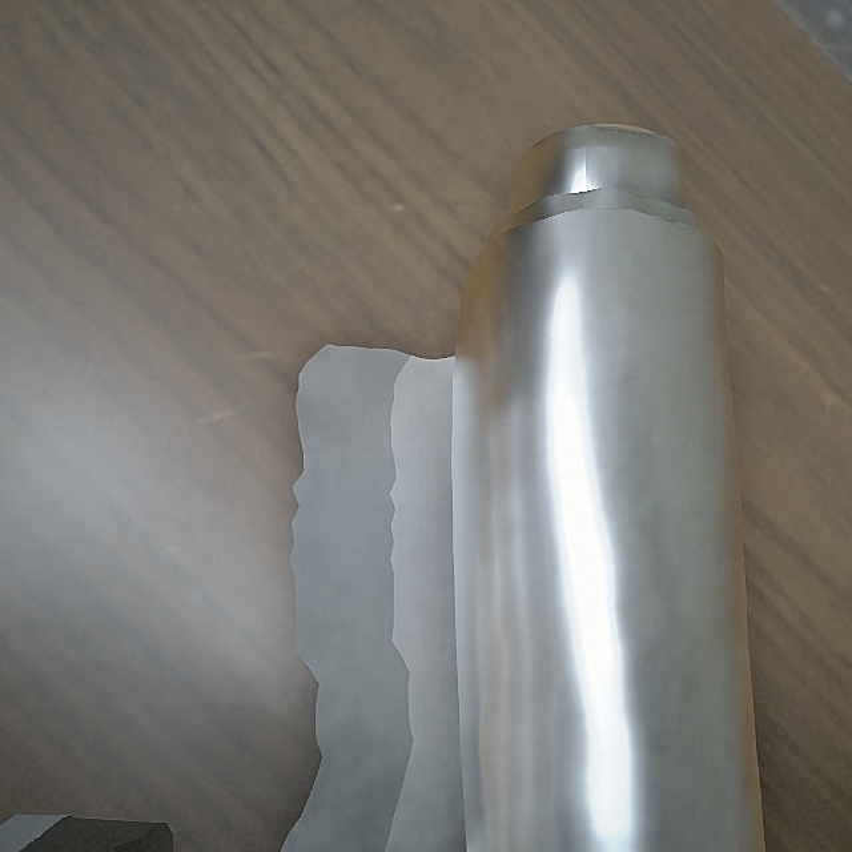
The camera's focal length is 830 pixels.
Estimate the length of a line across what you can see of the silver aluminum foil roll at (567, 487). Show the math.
Physical size ≈ 7.8 cm
Edges: (292, 487), (739, 487)
Size in the image = 739 − 292 = 447 px
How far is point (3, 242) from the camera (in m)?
0.168
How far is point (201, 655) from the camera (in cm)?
16.1
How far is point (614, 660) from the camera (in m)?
0.125
